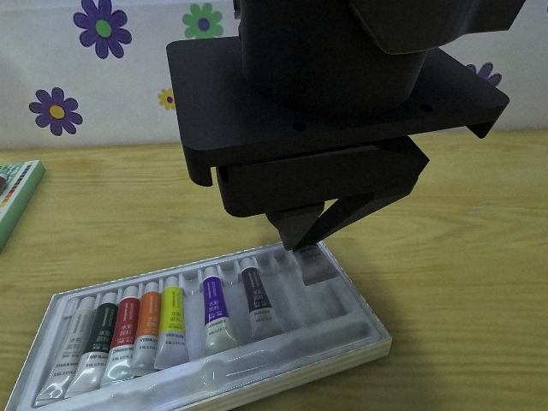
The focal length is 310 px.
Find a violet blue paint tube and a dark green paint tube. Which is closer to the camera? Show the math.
Violet blue paint tube: at (215, 314), depth ≈ 17.8 cm
Dark green paint tube: at (88, 361), depth ≈ 15.7 cm
Compare the depths: 15.7 < 17.8
Closer: dark green paint tube
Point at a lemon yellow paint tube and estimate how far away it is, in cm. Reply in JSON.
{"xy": [172, 355], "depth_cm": 16.1}
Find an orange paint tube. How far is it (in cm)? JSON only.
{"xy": [144, 345], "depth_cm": 16.2}
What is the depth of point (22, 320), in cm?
19.9
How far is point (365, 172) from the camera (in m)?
0.101
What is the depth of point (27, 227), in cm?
29.1
